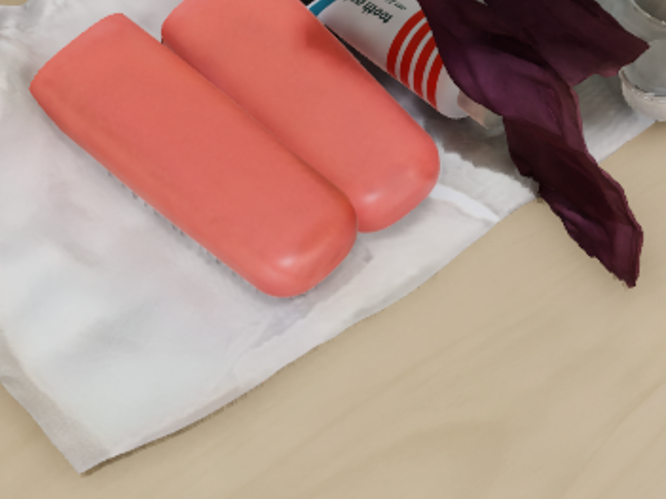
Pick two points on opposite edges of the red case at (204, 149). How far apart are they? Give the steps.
Actual span ≈ 4.1 cm
Endpoints: (155, 208), (240, 106)
Span in pixels = sqrt((240 - 155)^2 + (208 - 106)^2) = 133 px
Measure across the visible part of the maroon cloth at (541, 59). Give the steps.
Actual span ≈ 4.2 cm
Endpoints: (483, 106), (605, 9)
Span in pixels = sqrt((605 - 483)^2 + (106 - 9)^2) = 156 px
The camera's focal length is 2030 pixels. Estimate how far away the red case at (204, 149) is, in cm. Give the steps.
Depth = focal length * actual span / span in pixels = 2030 * 4.1 / 133 = 62.6 cm
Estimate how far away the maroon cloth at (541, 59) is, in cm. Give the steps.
Depth = focal length * actual span / span in pixels = 2030 * 4.2 / 156 = 54.7 cm
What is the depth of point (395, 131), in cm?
61.6
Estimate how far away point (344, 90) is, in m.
0.625
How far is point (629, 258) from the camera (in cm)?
59.2
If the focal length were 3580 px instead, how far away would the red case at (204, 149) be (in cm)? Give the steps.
Depth = focal length * actual span / span in pixels = 3580 * 4.1 / 133 = 110.4 cm
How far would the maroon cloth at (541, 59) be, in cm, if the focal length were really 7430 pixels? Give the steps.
Depth = focal length * actual span / span in pixels = 7430 * 4.2 / 156 = 200.0 cm
